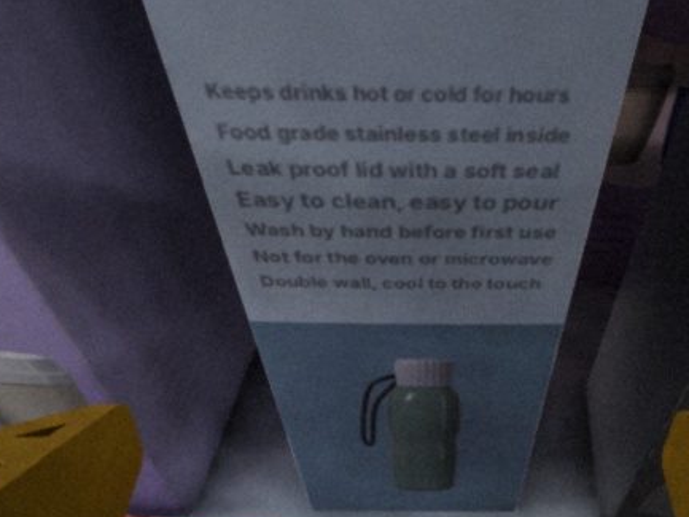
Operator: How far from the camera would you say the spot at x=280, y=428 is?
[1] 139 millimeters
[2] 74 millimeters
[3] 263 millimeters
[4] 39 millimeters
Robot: 3
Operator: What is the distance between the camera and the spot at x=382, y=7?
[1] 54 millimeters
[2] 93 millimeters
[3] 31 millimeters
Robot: 2
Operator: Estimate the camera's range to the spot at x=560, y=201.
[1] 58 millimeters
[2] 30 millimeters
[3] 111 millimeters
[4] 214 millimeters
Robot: 3
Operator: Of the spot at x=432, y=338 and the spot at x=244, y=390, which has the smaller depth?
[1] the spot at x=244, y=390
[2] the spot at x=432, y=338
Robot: 2
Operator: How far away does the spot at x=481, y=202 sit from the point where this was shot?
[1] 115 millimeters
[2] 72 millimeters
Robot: 1
